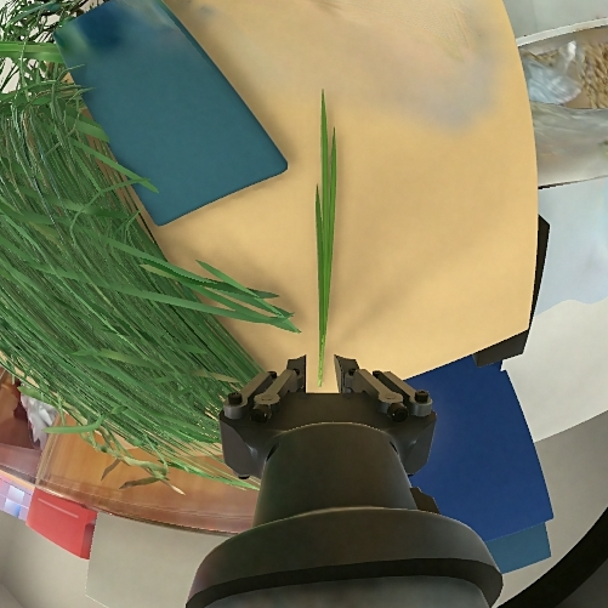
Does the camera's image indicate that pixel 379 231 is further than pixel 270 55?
Yes

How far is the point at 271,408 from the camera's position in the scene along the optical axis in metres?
0.119

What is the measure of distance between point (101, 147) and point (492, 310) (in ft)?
0.956

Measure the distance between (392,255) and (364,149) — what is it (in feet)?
0.229

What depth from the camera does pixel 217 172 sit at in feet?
0.457

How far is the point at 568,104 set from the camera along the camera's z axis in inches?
14.89

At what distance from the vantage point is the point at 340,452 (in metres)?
0.076

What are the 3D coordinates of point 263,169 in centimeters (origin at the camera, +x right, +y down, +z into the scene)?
(-1.9, -6.5, 13.9)

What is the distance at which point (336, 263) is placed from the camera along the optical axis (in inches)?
7.55

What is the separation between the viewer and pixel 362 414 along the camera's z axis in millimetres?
121

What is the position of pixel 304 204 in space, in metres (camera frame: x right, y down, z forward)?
(0.000, -0.055, 0.164)

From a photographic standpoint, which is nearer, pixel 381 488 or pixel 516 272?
pixel 381 488

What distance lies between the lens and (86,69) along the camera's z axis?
0.093 meters

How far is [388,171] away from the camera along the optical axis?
149mm

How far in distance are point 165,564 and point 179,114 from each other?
0.601 meters

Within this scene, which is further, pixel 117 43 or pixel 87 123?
pixel 87 123

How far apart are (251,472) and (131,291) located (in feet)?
0.387
